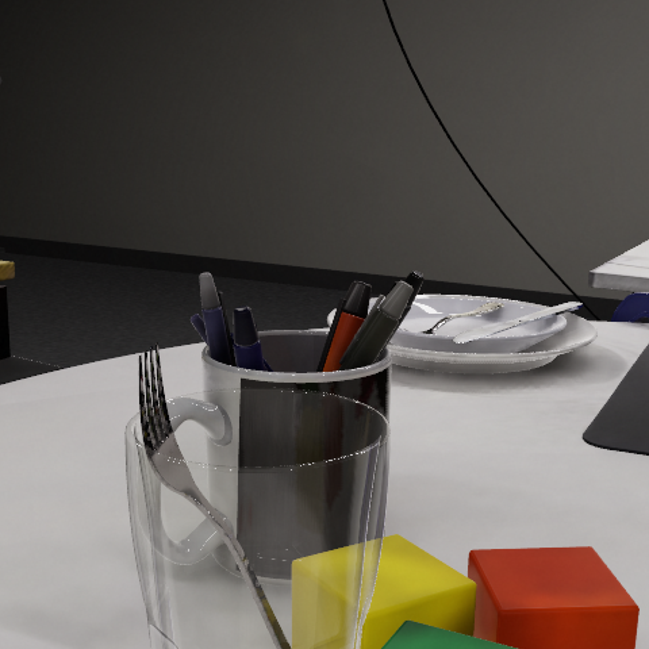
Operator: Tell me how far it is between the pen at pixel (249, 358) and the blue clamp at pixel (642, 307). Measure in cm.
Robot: 70.3 cm
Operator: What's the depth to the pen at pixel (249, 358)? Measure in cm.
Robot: 42.9 cm
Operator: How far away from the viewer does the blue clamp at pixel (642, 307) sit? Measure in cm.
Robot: 102.9 cm
